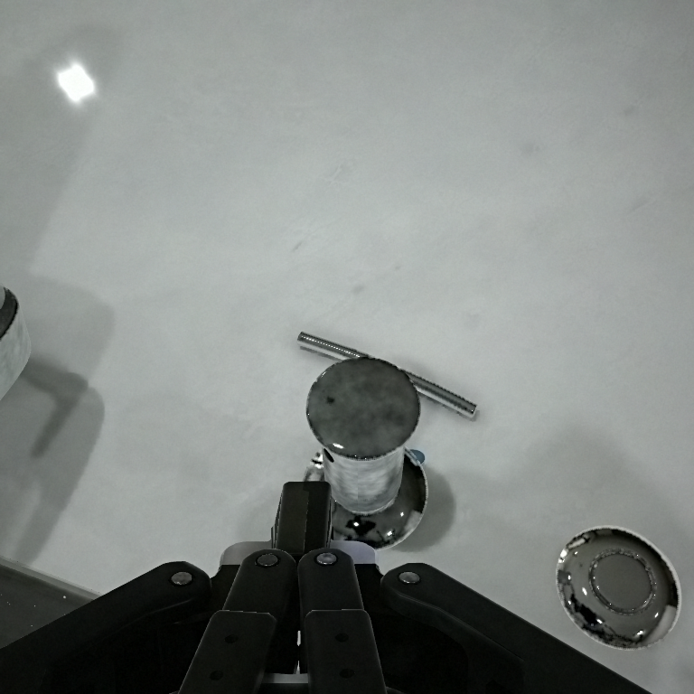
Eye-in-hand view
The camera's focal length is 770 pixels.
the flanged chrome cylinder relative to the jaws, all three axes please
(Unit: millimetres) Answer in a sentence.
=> It's 19 mm to the right, 10 mm up and 46 mm forward.
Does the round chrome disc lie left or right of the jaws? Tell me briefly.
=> Right, judging by the image.
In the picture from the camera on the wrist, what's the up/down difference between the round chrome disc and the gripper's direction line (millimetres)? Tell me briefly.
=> Target offset 64 mm down.
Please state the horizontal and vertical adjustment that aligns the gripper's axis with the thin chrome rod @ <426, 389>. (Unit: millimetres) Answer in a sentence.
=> Aligning the claw with the thin chrome rod @ <426, 389> in the end effector's frame takes 45 mm to the right and 14 mm down.
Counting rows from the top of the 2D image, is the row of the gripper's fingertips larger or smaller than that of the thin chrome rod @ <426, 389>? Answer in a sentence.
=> The row number is larger for the gripper's fingertips.
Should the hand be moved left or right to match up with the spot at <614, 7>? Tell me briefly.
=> Right.
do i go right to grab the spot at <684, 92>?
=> yes
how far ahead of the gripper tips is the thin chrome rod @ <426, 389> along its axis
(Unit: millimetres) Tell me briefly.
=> Close to 129 mm.
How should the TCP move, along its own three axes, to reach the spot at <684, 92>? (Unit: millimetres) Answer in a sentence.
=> In the gripper's own frame, the offset from the fingertips to the spot at <684, 92> is 205 mm to the right, 111 mm up and 282 mm forward.
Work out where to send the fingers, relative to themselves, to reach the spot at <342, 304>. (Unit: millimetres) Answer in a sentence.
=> Move 8 mm to the right, 14 mm up and 171 mm forward.
